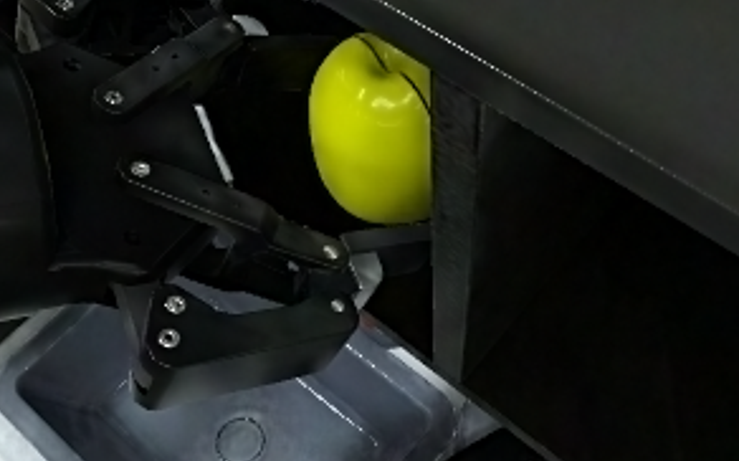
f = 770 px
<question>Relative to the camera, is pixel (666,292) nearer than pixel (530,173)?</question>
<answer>Nope.</answer>
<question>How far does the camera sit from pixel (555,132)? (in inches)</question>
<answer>5.0</answer>
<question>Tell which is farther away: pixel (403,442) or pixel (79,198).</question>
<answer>pixel (403,442)</answer>
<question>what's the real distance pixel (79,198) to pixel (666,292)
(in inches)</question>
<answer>7.9</answer>
